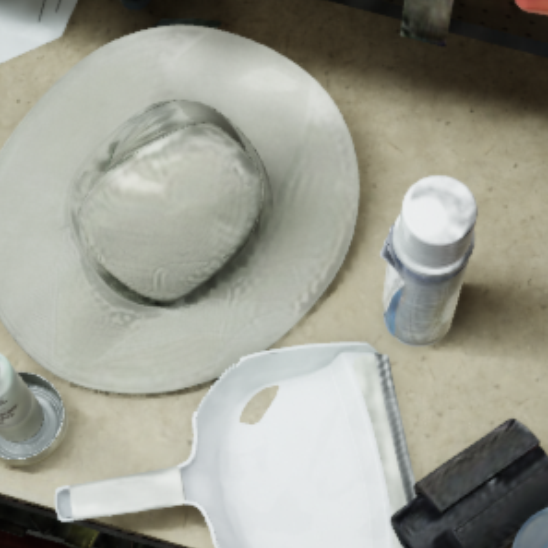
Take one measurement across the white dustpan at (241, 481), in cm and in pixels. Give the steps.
Real size ≈ 33.6 cm
Edges: (55, 502), (411, 462)
Size in the image = sqrt((411 - 55)^2 + (502 - 462)^2) = 358 px
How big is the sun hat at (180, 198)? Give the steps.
Real size ≈ 38.9 cm
Edges: (25, 353), (307, 72)
Size in the image = sqrt((307 - 25)^2 + (353 - 72)^2) = 398 px
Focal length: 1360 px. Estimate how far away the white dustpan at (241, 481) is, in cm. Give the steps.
Distance = focal length * real size / size in the image = 1360 * 33.6 / 358 = 127.6 cm
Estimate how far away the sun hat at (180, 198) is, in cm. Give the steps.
Distance = focal length * real size / size in the image = 1360 * 38.9 / 398 = 132.9 cm
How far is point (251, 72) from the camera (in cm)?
135.2
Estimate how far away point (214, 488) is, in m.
1.29
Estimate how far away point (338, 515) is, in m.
1.30
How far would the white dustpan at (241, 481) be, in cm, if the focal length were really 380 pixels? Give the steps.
Distance = focal length * real size / size in the image = 380 * 33.6 / 358 = 35.7 cm
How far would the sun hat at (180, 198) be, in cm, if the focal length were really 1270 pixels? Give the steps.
Distance = focal length * real size / size in the image = 1270 * 38.9 / 398 = 124.1 cm
